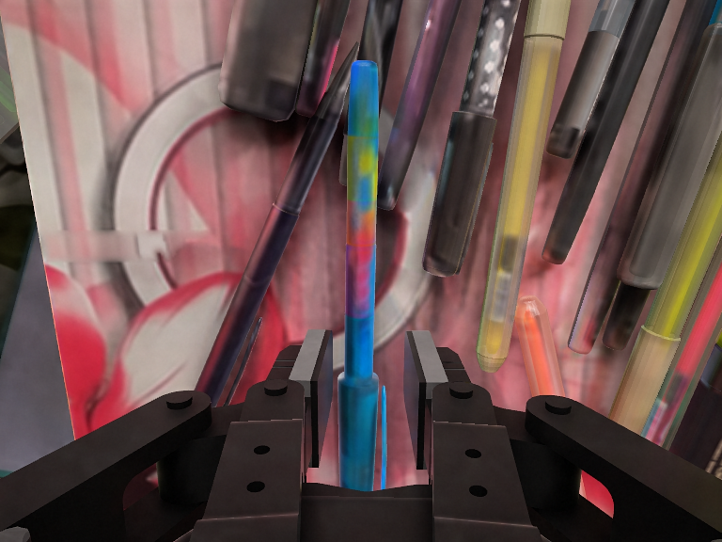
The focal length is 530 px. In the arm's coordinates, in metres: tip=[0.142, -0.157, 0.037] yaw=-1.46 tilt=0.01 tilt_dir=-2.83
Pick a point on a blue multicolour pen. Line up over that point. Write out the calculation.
Blue multicolour pen: at (363, 378)
Going straight down, the gripper lands at: (368, 350)
Offset right in the picture ≈ -0.002 m
Offset up in the picture ≈ -0.009 m
Picture right, in the arm's axes = (cos(yaw), sin(yaw)) = (cos(-1.46), sin(-1.46)) = (0.111, -0.994)
Picture up, in the arm's axes = (-sin(yaw), cos(yaw)) = (0.994, 0.111)
Move = offset right × picture right + offset up × picture up = -0.002 × (0.111, -0.994) + (-0.009) × (0.994, 0.111) = (-0.009, 0.001) m
Target = tip + move = (0.142, -0.157) + (-0.009, 0.001) = (0.133, -0.156) m
Distance to move = √((-0.009)² + 0.001²) = 0.009 m
Lined up to begin with (within 0.02 m)? 0.009 < 0.02, so yes
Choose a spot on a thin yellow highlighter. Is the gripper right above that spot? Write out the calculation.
Thin yellow highlighter: at (499, 278)
Going straight down, the gripper lands at: (368, 350)
Offset right in the picture ≈ 0.040 m
Offset up in the picture ≈ 0.023 m
Picture right, in the arm's axes = (cos(yaw), sin(yaw)) = (cos(-1.46), sin(-1.46)) = (0.111, -0.994)
Picture up, in the arm's axes = (-sin(yaw), cos(yaw)) = (0.994, 0.111)
Move = offset right × picture right + offset up × picture up = 0.040 × (0.111, -0.994) + 0.023 × (0.994, 0.111) = (0.027, -0.037) m
Target = tip + move = (0.142, -0.157) + (0.027, -0.037) = (0.169, -0.194) m
Distance to move = √(0.027² + (-0.037)²) = 0.046 m
Lined up (within 0.02 m)? 0.046 ≥ 0.02, so no
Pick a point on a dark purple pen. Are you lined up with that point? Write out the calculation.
Dark purple pen: at (300, 183)
Going straight down, the gripper lands at: (368, 350)
Offset right in the picture ≈ -0.021 m
Offset up in the picture ≈ 0.051 m
Picture right, in the arm's axes = (cos(yaw), sin(yaw)) = (cos(-1.46), sin(-1.46)) = (0.111, -0.994)
Picture up, in the arm's axes = (-sin(yaw), cos(yaw)) = (0.994, 0.111)
Move = offset right × picture right + offset up × picture up = -0.021 × (0.111, -0.994) + 0.051 × (0.994, 0.111) = (0.048, 0.027) m
Target = tip + move = (0.142, -0.157) + (0.048, 0.027) = (0.190, -0.130) m
Distance to move = √(0.048² + 0.027²) = 0.055 m
Lined up (within 0.02 m)? 0.055 ≥ 0.02, so no
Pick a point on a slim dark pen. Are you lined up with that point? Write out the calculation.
Slim dark pen: at (422, 87)
Going straight down, the gripper lands at: (368, 350)
Offset right in the picture ≈ 0.014 m
Offset up in the picture ≈ 0.078 m
Picture right, in the arm's axes = (cos(yaw), sin(yaw)) = (cos(-1.46), sin(-1.46)) = (0.111, -0.994)
Picture up, in the arm's axes = (-sin(yaw), cos(yaw)) = (0.994, 0.111)
Move = offset right × picture right + offset up × picture up = 0.014 × (0.111, -0.994) + 0.078 × (0.994, 0.111) = (0.079, -0.005) m
Target = tip + move = (0.142, -0.157) + (0.079, -0.005) = (0.221, -0.162) m
Distance to move = √(0.079² + (-0.005)²) = 0.079 m
Lined up (within 0.02 m)? 0.079 ≥ 0.02, so no
